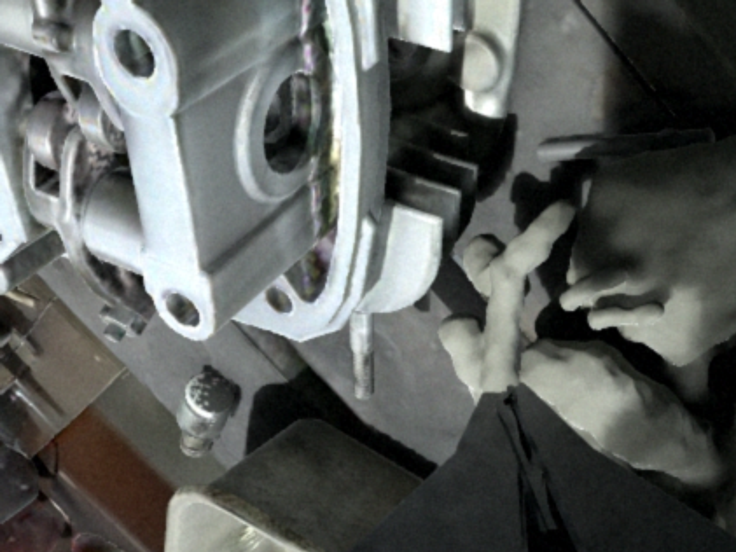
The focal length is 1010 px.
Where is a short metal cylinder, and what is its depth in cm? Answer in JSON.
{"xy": [215, 402], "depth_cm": 38.4}
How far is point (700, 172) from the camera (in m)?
0.221
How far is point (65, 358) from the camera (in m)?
0.916
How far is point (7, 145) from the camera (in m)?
0.206
